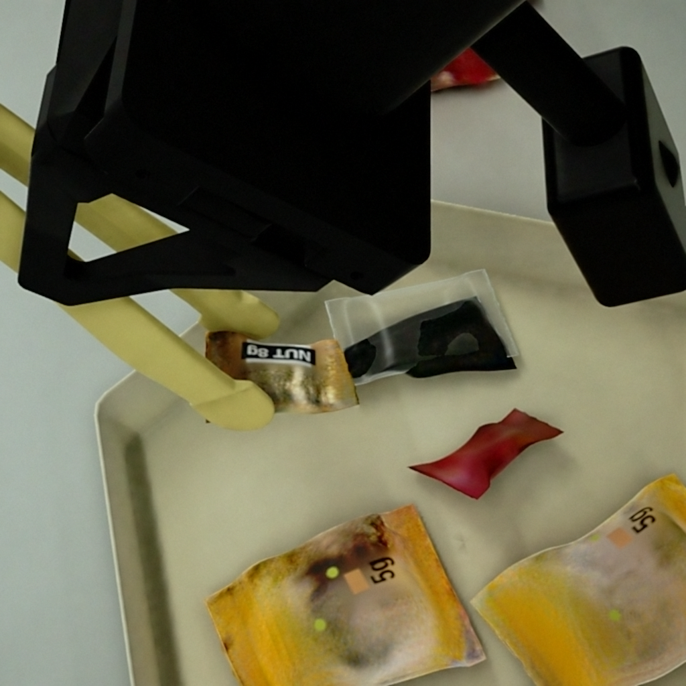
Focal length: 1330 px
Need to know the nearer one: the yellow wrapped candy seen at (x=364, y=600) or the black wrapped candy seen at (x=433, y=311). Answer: The yellow wrapped candy
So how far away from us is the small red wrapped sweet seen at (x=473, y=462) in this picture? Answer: ~15.5 inches
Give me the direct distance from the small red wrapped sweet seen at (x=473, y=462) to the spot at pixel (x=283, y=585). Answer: ~2.7 inches
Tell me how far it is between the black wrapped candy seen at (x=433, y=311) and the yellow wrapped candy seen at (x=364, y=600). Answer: ~4.1 inches
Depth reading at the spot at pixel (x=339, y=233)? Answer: ~9.1 inches
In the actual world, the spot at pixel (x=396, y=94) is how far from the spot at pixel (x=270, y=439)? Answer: ~7.7 inches
